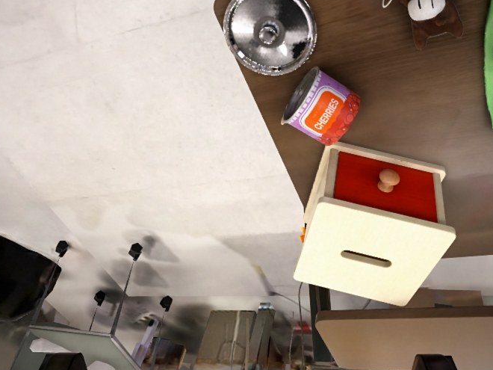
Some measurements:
Straight-line range from the fingertips to the wooden box at [397, 201]: 40.4 centimeters.
The gap from the gripper tips to the silver lid at [279, 19] is around 39.1 centimeters.
The lateral move that lines the hand up with pixel [317, 26] is 6.3 centimeters right.
Horizontally, pixel [424, 261] is offset from the gripper to the right.
Distance from the fingertips to pixel [318, 51]: 39.9 centimeters.
Depth-wise, along the approach, pixel [317, 26] lies in front of the fingers by 38.8 centimeters.
